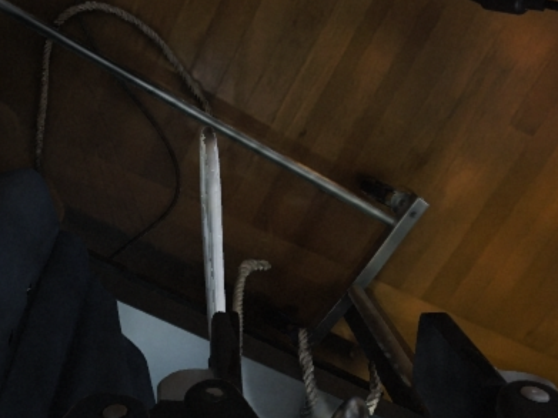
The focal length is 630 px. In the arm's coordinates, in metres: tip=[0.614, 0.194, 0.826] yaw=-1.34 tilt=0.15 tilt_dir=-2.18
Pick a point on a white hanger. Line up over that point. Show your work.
White hanger: pixel (207, 160)
Going straight down, the gripper lands at: (171, 26)
Gap right in the image ≈ -0.024 m (as if seen from straight overhead; perspective puts the point's pixel right of the landing spot)
Gap up in the image ≈ 0.026 m (as if seen from straight overhead; perspective puts the point's pixel below the landing spot)
Image right, in the arm's axes = (cos(yaw), sin(yaw)) = (cos(-1.34), sin(-1.34)) = (0.229, -0.973)
Image up, in the arm's axes = (-sin(yaw), cos(yaw)) = (0.973, 0.229)
Move = gap right × image right + gap up × image up = -0.024 × (0.229, -0.973) + 0.026 × (0.973, 0.229) = (0.020, 0.029) m
Goal = tip + move = (0.614, 0.194) + (0.020, 0.029) = (0.634, 0.223) m
Distance to move = √(0.020² + 0.029²) = 0.035 m
Lined up to begin with (within 0.02 m)? 0.035 ≥ 0.02, so no
